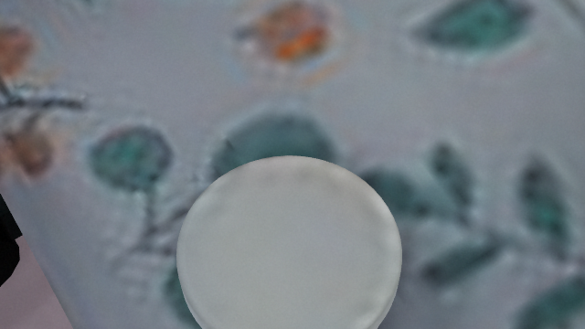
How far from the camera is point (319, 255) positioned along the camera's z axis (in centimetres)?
31.9

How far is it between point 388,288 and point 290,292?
24mm

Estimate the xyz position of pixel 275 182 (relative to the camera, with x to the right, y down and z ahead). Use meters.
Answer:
(-0.004, 0.005, 0.328)

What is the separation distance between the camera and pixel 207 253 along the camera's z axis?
0.320 m

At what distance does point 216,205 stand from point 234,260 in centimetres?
1.6

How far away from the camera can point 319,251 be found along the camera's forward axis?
1.048ft

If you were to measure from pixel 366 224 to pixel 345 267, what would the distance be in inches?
0.50

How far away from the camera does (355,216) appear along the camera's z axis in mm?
323

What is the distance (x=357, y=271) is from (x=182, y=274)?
43 mm

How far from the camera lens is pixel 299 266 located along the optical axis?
1.043 ft

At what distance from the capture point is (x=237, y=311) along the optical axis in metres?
0.313

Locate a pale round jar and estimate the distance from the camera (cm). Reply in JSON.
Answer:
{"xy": [319, 214], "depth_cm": 32.4}

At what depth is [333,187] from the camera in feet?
1.072

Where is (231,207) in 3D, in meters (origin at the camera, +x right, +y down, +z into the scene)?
(-0.015, 0.011, 0.325)

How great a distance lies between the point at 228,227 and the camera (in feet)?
1.058
